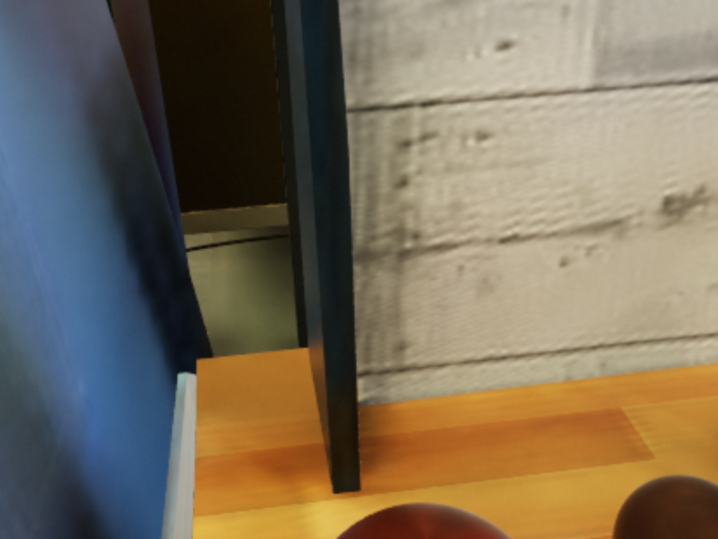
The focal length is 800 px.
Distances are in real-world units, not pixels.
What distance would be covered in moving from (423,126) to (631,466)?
139 millimetres

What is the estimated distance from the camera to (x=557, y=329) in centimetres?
31.2

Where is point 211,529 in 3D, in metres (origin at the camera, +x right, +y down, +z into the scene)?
(-0.049, 0.085, 0.260)

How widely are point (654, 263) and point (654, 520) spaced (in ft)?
0.436

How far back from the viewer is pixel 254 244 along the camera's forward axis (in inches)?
65.20

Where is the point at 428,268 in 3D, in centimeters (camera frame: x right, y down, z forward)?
(2.5, 0.0, 29.0)

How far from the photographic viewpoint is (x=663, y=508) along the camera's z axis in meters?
0.196

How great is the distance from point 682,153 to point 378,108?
112 millimetres

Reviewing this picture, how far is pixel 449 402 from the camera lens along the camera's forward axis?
12.41 inches

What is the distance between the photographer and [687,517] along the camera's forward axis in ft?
0.627

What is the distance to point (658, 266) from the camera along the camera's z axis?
12.04 inches

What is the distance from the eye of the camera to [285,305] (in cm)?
143.5

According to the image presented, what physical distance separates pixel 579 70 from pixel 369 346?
0.403 feet

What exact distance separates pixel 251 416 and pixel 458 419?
80mm

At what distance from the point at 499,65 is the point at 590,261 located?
0.086 metres

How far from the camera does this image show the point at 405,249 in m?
0.285

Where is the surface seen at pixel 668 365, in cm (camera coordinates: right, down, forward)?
(12.7, 4.0, 33.0)

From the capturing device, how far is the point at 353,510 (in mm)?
266
